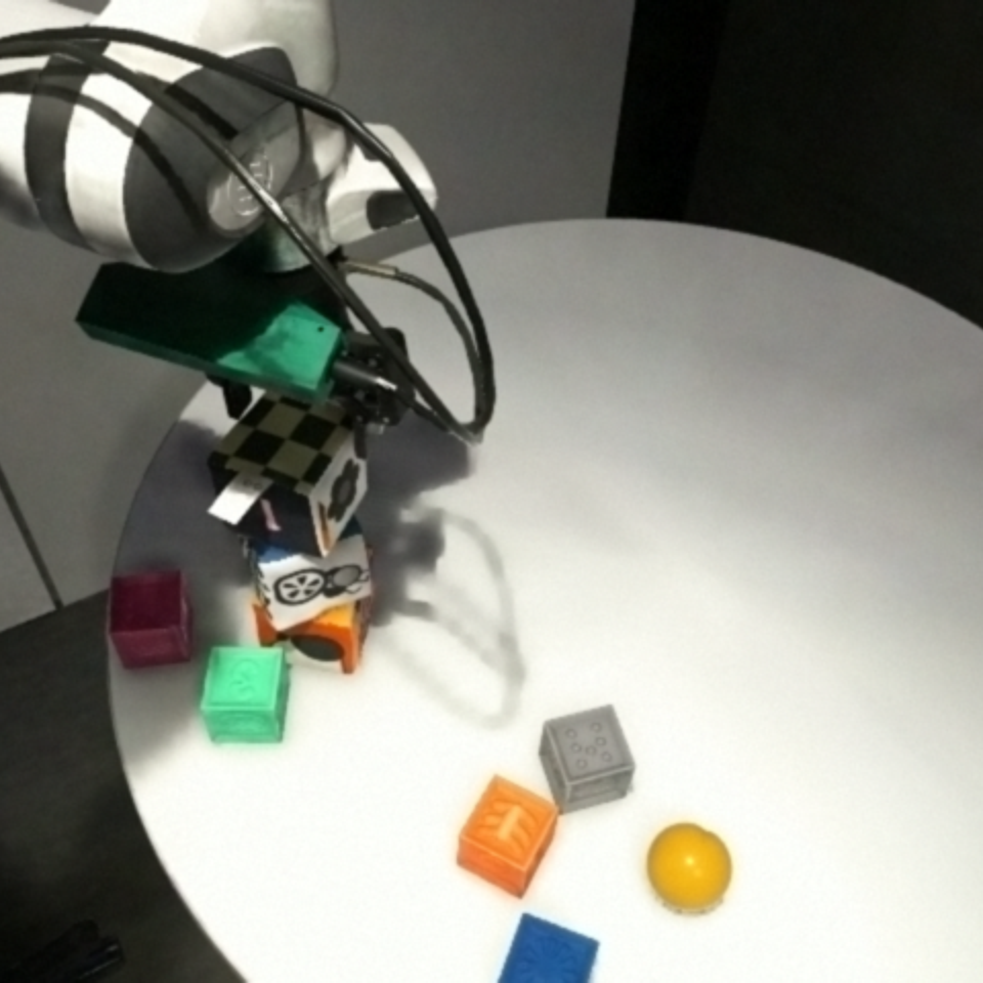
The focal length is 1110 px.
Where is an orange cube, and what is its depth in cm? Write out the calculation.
Position in the image: (519, 818)
Edges: (483, 880), (530, 790)
Span in pixels = √((530 − 483)² + (880 − 790)²) = 102 px
Actual span ≈ 7.5 cm
Distance = focal length × actual span / span in pixels = 1110 × 7.5 / 102 = 81.6 cm
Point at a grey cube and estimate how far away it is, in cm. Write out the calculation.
Position in the image: (582, 775)
Edges: (573, 713), (599, 804)
Span in pixels = √((599 − 573)² + (804 − 713)²) = 95 px
Actual span ≈ 7.6 cm
Distance = focal length × actual span / span in pixels = 1110 × 7.6 / 95 = 88.8 cm
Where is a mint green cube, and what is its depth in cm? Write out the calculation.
Position in the image: (242, 705)
Edges: (245, 647), (245, 743)
Span in pixels = 743 − 647 = 96 px
Actual span ≈ 7.5 cm
Distance = focal length × actual span / span in pixels = 1110 × 7.5 / 96 = 86.7 cm
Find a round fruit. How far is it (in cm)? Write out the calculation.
Position in the image: (676, 879)
Edges: (649, 848), (728, 887)
Span in pixels = √((728 − 649)² + (887 − 848)²) = 88 px
Actual span ≈ 6.1 cm
Distance = focal length × actual span / span in pixels = 1110 × 6.1 / 88 = 76.9 cm
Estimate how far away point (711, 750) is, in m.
0.89
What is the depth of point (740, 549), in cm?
102.4
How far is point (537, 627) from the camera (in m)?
0.95
